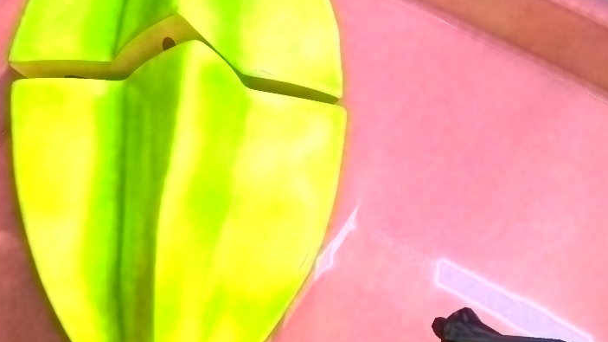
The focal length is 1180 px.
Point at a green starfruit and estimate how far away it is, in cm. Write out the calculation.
Location: (167, 257)
Edge pixels: (33, 260), (336, 191)
Apparent size = sqrt((336 - 33)^2 + (260 - 191)^2) = 311 px
Real size ≈ 4.4 cm
Distance from the camera = focal length * real size / apparent size = 1180 * 4.4 / 311 = 16.7 cm
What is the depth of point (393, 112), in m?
0.206
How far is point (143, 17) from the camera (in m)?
0.163
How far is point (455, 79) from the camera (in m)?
0.209
